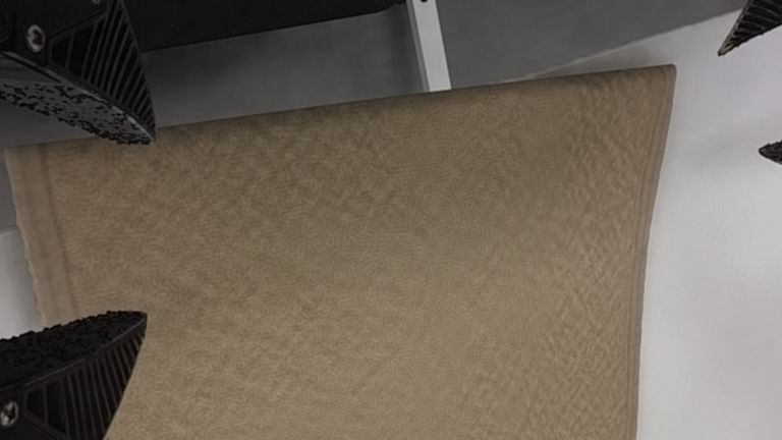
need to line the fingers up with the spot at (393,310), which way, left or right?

Right

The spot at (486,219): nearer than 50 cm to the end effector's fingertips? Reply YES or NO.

YES

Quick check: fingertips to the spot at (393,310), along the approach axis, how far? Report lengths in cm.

14.6 cm

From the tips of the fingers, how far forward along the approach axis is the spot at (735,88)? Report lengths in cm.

25.5 cm

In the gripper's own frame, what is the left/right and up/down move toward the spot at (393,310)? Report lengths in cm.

Right 6.3 cm; down 3.8 cm

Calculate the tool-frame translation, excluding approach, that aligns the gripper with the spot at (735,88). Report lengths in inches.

Right 10.9 in; up 3.8 in

